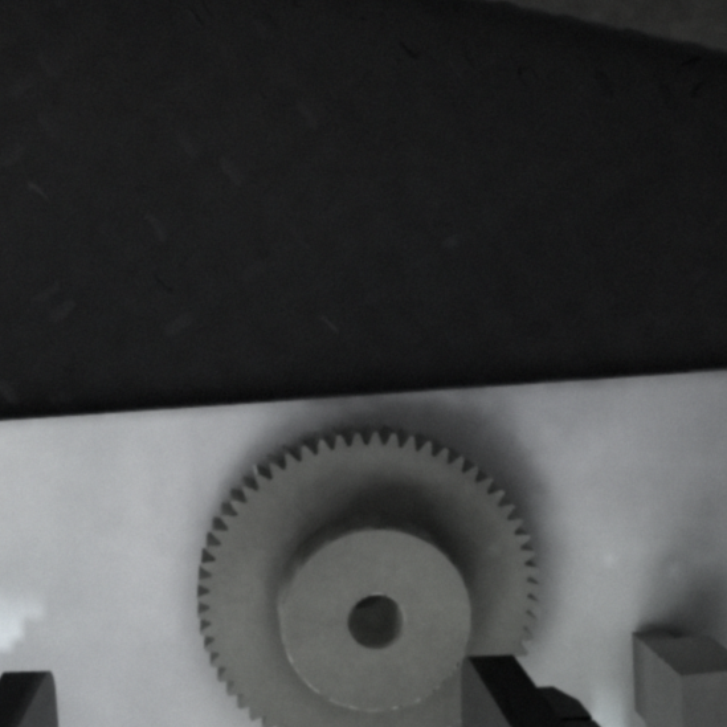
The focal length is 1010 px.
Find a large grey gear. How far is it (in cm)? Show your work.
Position in the image: (397, 669)
Edges: (253, 720), (471, 463)
Size in the image = √((471 − 253)² + (720 − 463)²) = 337 px
True size ≈ 6.2 cm
Depth = focal length × true size / size in the image = 1010 × 6.2 / 337 = 18.6 cm
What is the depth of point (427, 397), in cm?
18.9
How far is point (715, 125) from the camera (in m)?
0.184
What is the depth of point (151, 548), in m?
0.194
